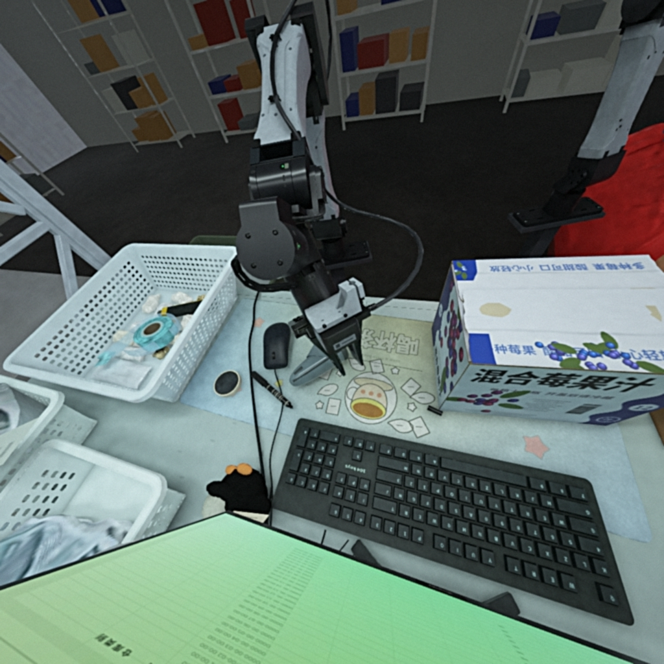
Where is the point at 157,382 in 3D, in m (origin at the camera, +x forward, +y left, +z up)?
(0.428, 0.306, -0.089)

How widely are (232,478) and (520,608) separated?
0.418m

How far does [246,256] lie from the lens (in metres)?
0.228

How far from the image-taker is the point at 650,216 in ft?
2.685

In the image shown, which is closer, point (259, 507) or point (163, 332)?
point (259, 507)

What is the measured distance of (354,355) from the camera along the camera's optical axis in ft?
1.176

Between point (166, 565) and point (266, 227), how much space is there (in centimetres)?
28.3

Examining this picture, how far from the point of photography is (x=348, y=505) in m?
0.371

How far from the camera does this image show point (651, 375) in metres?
0.254

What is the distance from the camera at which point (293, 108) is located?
0.931 ft

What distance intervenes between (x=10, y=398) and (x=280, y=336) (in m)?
0.538

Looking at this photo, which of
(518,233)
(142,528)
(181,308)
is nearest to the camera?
(142,528)

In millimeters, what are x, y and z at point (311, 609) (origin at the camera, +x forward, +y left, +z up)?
(179, 15, -204)

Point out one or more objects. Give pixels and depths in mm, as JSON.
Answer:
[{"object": "flat packet", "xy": [118, 370], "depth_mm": 601}, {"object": "black keyboard", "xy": [395, 498], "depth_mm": 364}, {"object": "white plastic basket", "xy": [156, 382], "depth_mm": 426}, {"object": "cardboard case", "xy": [543, 315], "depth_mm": 305}, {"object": "teal tape roll", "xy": [155, 334], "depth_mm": 597}]

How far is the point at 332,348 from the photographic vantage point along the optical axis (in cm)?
24.7

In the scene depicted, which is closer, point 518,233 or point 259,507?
point 259,507

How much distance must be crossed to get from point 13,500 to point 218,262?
566mm

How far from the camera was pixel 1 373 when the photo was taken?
2.259 feet
